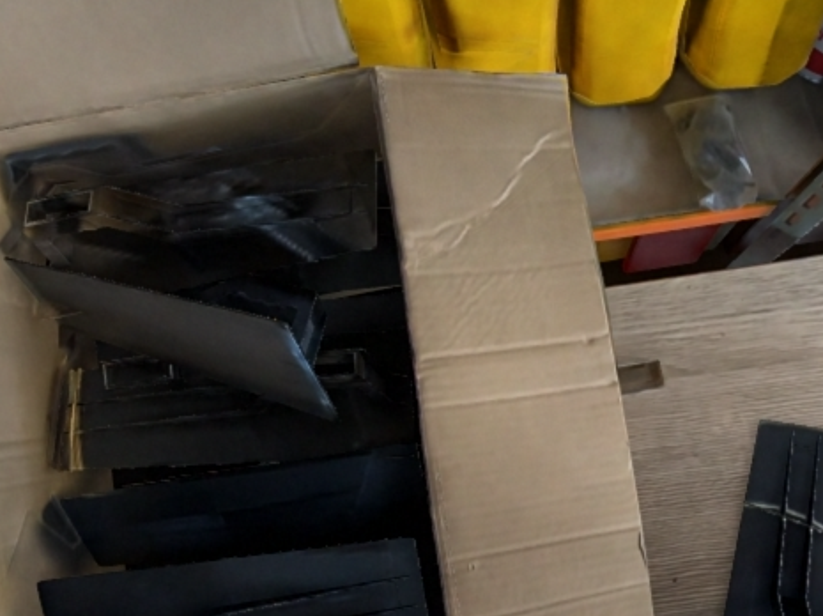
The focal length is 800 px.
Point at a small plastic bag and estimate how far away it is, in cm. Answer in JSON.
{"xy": [737, 184], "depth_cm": 77.4}
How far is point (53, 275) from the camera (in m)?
0.626
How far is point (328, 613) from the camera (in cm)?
65.2
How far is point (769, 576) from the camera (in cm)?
76.1
